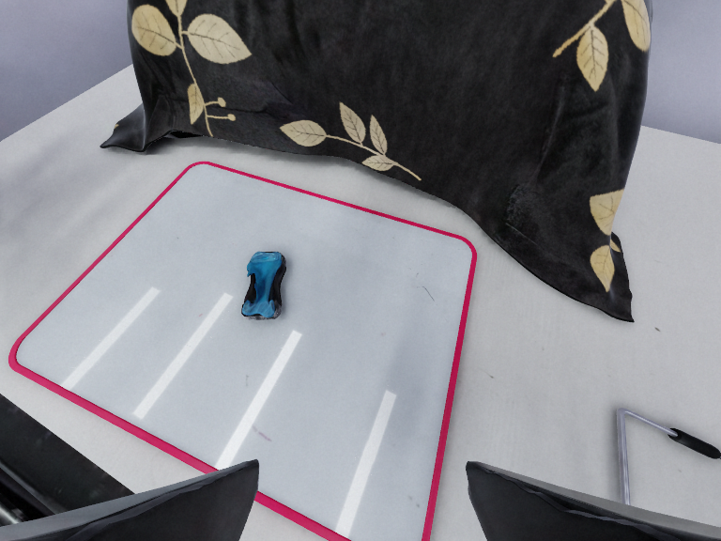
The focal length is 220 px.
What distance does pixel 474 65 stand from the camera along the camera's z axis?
0.188 metres

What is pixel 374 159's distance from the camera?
0.930 feet

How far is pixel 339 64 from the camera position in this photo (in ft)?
0.711

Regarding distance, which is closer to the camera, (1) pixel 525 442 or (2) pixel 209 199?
(1) pixel 525 442

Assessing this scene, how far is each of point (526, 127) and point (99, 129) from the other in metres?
0.618

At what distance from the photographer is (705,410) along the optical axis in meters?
0.197

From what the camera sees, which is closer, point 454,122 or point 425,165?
point 454,122

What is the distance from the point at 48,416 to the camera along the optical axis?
19.6 centimetres

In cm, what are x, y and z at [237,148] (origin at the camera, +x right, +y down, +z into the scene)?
(-19.5, -19.2, 34.1)

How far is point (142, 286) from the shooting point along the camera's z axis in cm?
24.1

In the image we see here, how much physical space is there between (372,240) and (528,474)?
0.255m

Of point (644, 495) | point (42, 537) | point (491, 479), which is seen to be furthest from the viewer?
point (644, 495)

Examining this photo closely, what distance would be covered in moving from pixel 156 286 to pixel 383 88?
12.75 inches

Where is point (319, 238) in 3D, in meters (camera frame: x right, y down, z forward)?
(-0.051, -0.040, 0.267)

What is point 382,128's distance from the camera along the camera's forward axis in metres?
0.253

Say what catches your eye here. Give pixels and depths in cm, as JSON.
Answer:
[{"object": "metal stand", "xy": [681, 439], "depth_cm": 18.1}, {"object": "whiteboard", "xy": [293, 386], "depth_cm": 20.1}]

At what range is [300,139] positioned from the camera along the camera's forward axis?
11.37 inches

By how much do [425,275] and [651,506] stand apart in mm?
251
